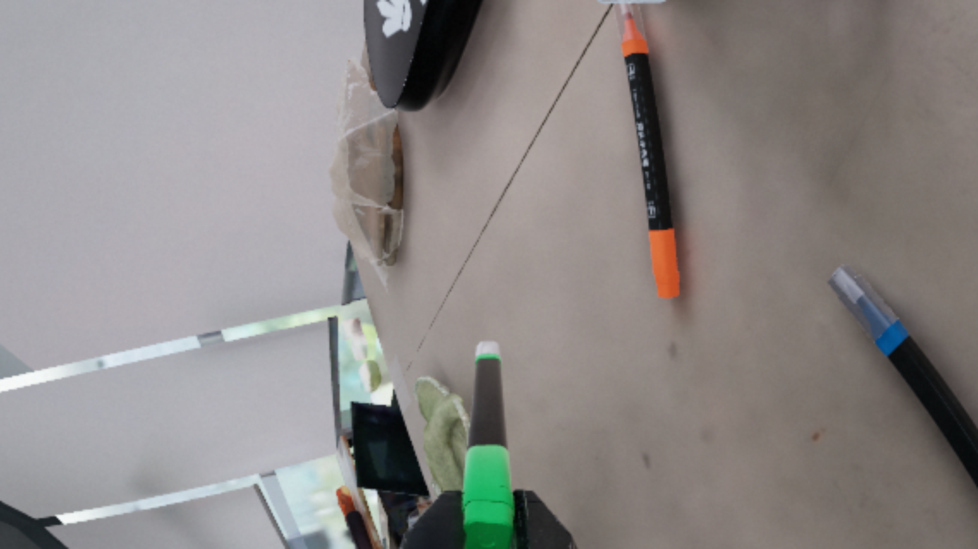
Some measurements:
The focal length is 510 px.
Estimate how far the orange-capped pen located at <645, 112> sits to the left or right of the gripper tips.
Around 7.2 centimetres to the right.
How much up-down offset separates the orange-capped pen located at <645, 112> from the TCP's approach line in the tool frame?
Around 5.7 centimetres up, I think.
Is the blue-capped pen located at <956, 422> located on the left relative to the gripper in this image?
no
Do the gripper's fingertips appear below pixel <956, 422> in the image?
Yes.
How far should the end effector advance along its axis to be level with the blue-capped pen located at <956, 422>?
Estimated 1.1 centimetres.
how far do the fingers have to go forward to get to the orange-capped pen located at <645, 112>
Something like 16.3 centimetres.
